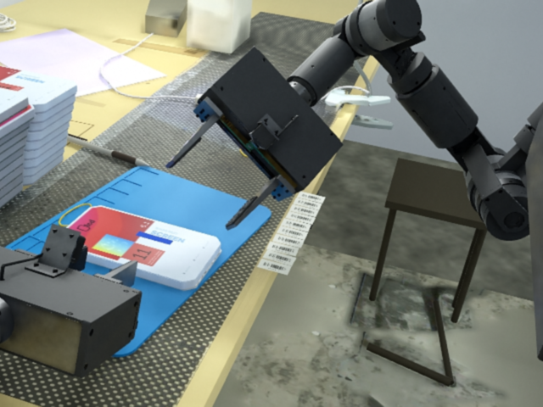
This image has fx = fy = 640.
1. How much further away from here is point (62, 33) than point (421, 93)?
527 millimeters
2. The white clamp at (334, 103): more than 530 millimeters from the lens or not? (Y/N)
Y
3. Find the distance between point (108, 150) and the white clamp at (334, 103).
409 millimeters
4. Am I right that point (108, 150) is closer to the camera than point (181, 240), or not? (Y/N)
N
